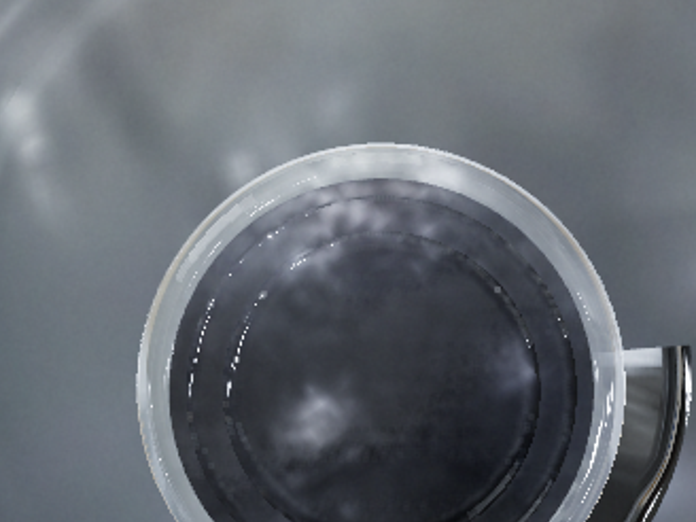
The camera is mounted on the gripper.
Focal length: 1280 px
Between the spot at pixel (340,361) and the spot at pixel (217,476), how far is it? Report lengths in millimetres. Answer in a sentence. The distance is about 10 mm.
What distance is the spot at pixel (268,291) from the camera at? Report lengths in millimetres. Tell me briefly. Roughly 81 mm.
Guess how far the spot at pixel (217,476) is from the lens. Report lengths in millimetres. Tell me briefly. 80 mm, roughly.
camera to the spot at pixel (363,187) distance pls
Report lengths in millimetres. Answer in a sentence. I'd say 80 mm.
